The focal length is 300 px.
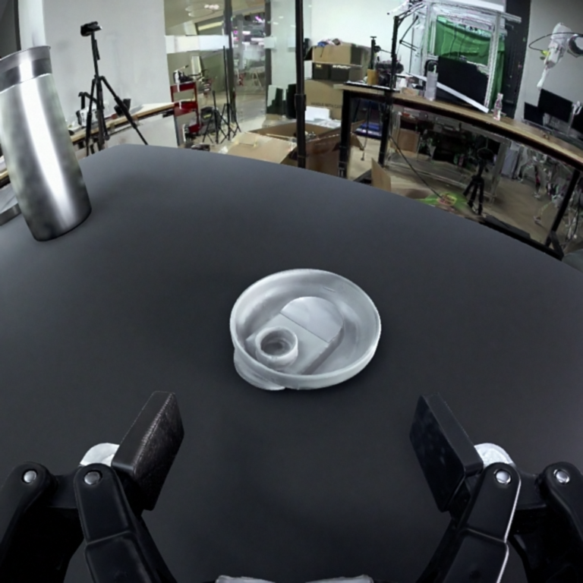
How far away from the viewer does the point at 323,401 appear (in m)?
0.153

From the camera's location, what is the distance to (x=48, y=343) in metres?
0.173

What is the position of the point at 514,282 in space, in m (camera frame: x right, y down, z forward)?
(0.207, -0.008, 0.226)

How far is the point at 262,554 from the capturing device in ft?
0.308

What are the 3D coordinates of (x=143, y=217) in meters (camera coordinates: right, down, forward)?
(-0.168, -0.084, 0.307)

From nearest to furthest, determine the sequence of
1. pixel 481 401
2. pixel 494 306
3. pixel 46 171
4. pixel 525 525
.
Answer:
pixel 525 525
pixel 481 401
pixel 494 306
pixel 46 171

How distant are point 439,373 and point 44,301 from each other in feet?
1.038

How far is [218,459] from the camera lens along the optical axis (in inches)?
5.02

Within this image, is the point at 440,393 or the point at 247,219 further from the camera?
the point at 247,219

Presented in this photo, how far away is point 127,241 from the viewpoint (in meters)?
0.270

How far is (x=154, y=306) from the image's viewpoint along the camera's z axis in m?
0.204

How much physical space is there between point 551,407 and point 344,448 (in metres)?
0.144

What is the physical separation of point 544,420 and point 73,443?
0.924ft

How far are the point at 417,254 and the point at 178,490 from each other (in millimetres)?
252

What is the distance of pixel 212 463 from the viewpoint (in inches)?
4.95

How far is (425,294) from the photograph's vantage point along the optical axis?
214 millimetres

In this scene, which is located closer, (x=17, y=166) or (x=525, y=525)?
(x=525, y=525)
